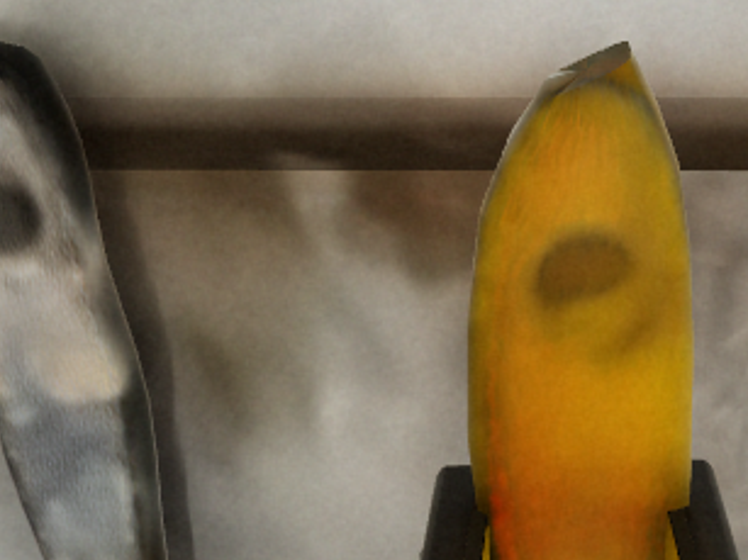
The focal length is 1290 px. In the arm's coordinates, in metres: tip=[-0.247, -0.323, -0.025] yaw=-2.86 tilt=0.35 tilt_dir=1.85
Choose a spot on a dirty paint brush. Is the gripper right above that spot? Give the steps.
Dirty paint brush: at (64, 308)
Going straight down, the gripper lands at: (570, 384)
Gap right in the picture ≈ -0.064 m
Gap up in the picture ≈ 0.025 m
Picture right, in the arm's axes = (cos(yaw), sin(yaw)) = (cos(-2.86), sin(-2.86)) = (-0.961, -0.278)
Picture up, in the arm's axes = (-sin(yaw), cos(yaw)) = (0.278, -0.961)
Move = gap right × picture right + gap up × picture up = -0.064 × (-0.961, -0.278) + 0.025 × (0.278, -0.961) = (0.068, -0.006) m
New position = tip + move = (-0.247, -0.323) + (0.068, -0.006) = (-0.179, -0.329) m
Distance to move = √(0.068² + (-0.006)²) = 0.068 m
Lined up (within 0.02 m)? 0.068 ≥ 0.02, so no
